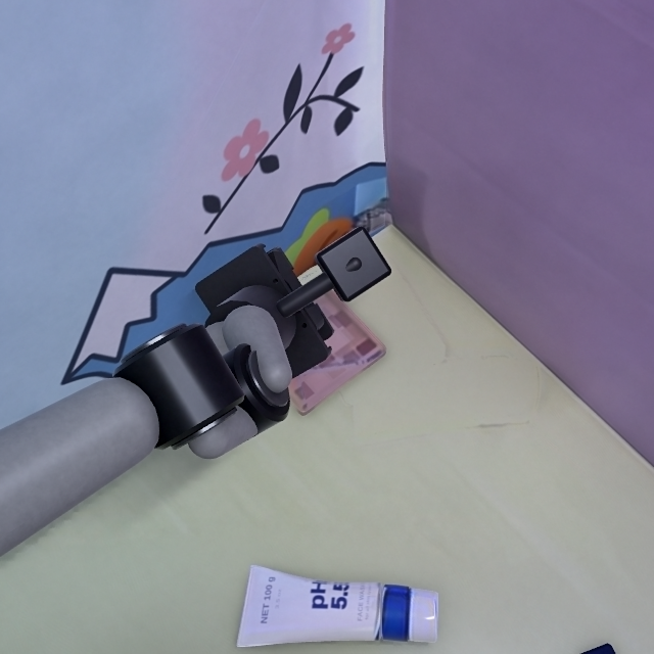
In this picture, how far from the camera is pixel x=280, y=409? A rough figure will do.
59 cm

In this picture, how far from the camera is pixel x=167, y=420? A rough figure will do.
52 cm

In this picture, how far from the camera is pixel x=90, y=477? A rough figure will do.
50 cm

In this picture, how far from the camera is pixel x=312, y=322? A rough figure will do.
69 cm

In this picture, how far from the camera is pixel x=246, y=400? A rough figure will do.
57 cm

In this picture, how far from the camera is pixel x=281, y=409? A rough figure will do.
59 cm

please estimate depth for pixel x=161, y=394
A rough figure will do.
52 cm

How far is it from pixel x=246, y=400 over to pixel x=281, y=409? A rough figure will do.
3 cm

